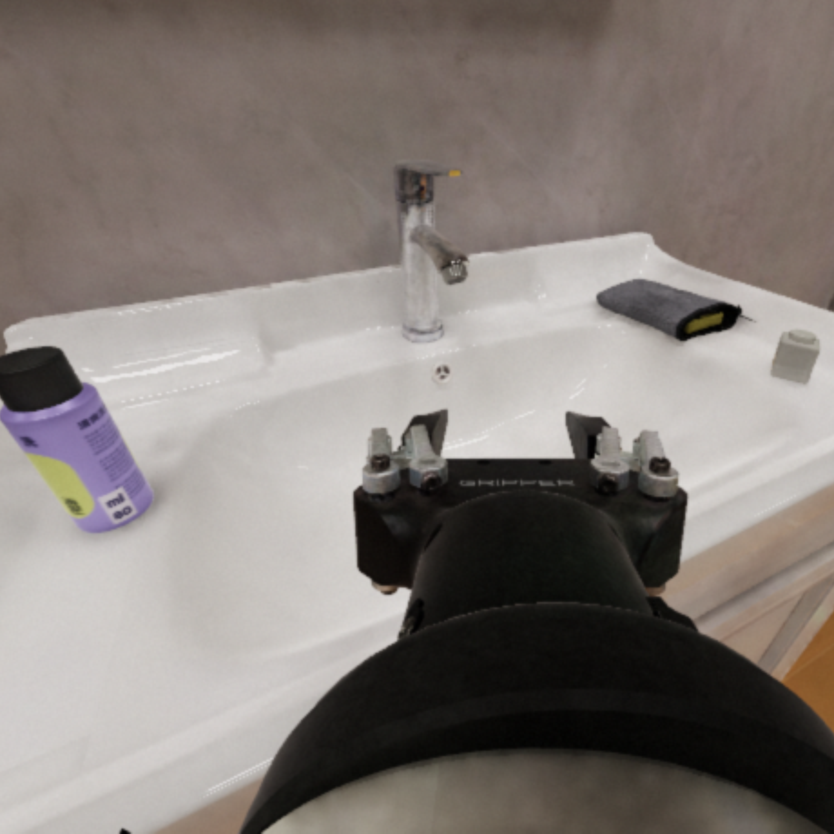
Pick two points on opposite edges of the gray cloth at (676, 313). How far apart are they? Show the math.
Actual size ~ 16.8 cm
Opposite edges: (600, 291), (728, 328)
Size in the image = sqrt((728 - 600)**2 + (328 - 291)**2) = 133 px
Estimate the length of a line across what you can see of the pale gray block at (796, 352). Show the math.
Actual size ~ 5.1 cm
Opposite edges: (788, 380), (804, 330)
Size in the image = sqrt((804 - 788)**2 + (380 - 330)**2) = 52 px
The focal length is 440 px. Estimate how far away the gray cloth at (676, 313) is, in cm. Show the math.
Depth = focal length * actual size / size in the image = 440 * 16.8 / 133 = 55.6 cm
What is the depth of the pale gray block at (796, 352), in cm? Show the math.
Depth = focal length * actual size / size in the image = 440 * 5.1 / 52 = 43.2 cm
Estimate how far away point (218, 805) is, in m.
0.156
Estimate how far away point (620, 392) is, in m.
0.565
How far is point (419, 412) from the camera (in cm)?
52.9
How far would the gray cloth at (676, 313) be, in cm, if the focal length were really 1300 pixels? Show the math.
Depth = focal length * actual size / size in the image = 1300 * 16.8 / 133 = 164.2 cm
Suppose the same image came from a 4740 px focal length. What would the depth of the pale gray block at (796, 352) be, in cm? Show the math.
Depth = focal length * actual size / size in the image = 4740 * 5.1 / 52 = 464.9 cm
